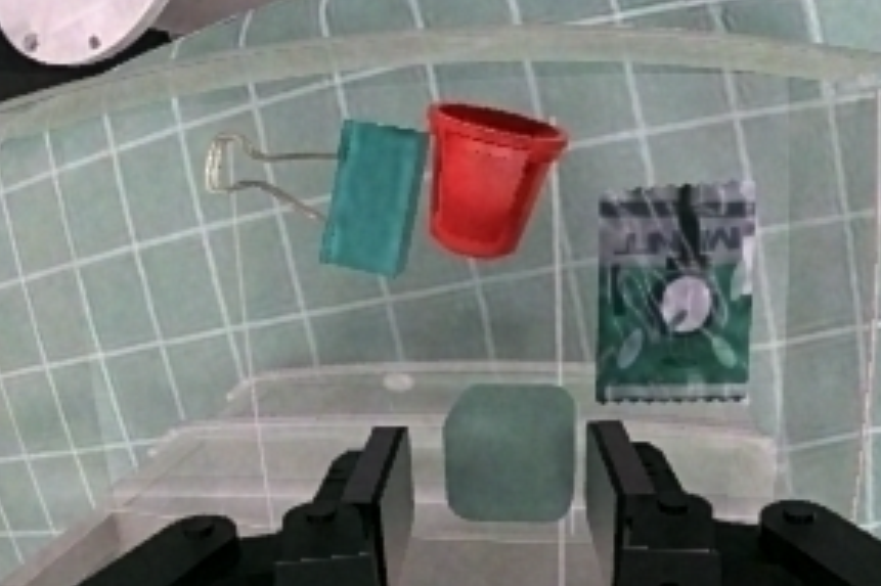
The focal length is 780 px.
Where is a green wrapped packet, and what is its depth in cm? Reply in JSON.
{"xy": [698, 240], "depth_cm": 16.4}
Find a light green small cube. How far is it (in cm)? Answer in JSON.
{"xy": [517, 440], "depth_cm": 16.0}
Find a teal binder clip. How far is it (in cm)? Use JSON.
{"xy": [366, 243], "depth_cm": 17.4}
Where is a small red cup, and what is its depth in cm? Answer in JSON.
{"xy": [511, 148], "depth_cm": 14.6}
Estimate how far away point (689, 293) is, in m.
0.166
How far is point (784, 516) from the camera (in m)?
0.106
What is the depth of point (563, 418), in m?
0.161
